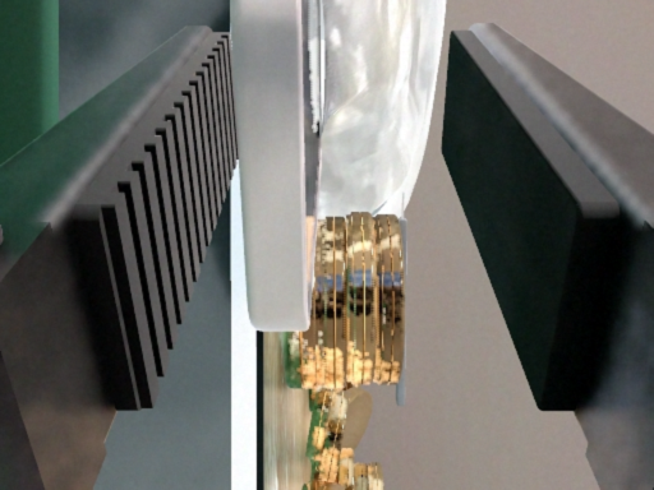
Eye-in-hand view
- Tell me which of the spot at (263, 82) and the spot at (636, 400) is more distant from the lens. Reply in plain English.
- In terms of distance to the camera, between the spot at (263, 82) and the spot at (636, 400) the larger belongs to the spot at (263, 82).
- How far does the camera sit from the spot at (318, 336)? Answer in cm. Reply in plain English.
- The spot at (318, 336) has a depth from the camera of 25.2 centimeters.
- What is the depth value of the spot at (397, 86)? Answer in cm. Reply in plain English.
- The range from the camera to the spot at (397, 86) is 28.9 centimeters.
- distance from camera to the spot at (494, 44)? Answer in cm. Reply in plain English.
- Seen from the camera, the spot at (494, 44) lies at a depth of 9.0 centimeters.
- What distance separates the spot at (621, 222) from the camera? Answer in cm. Reply in plain English.
- The depth of the spot at (621, 222) is 4.8 centimeters.
- How far into the scene is the spot at (358, 17), counting from the camera? Answer in cm. Reply in plain English.
- In this image, the depth of the spot at (358, 17) is roughly 24.1 centimeters.
- Checking: how far is the spot at (318, 336) from the spot at (636, 400)? Answer in cm. Reply in plain English.
- Going straight from the spot at (318, 336) to the spot at (636, 400) covers 20.9 centimeters.
